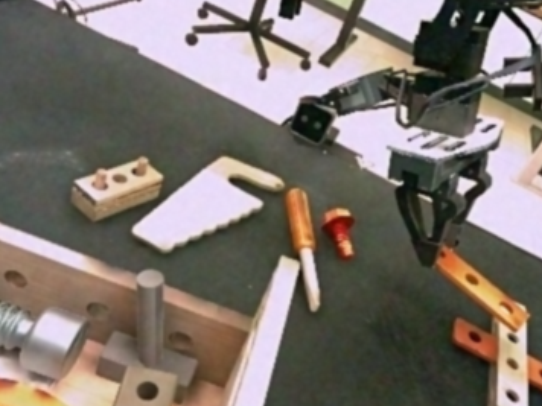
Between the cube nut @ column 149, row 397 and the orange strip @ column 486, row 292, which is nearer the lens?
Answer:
cube nut
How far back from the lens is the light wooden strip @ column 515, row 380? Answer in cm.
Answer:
46
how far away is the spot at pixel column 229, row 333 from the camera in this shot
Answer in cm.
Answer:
34
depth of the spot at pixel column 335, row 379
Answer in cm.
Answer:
43
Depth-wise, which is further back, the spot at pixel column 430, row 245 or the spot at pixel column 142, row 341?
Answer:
spot at pixel column 430, row 245
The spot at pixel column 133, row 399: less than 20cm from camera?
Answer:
no
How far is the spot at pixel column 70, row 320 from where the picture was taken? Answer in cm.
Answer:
33
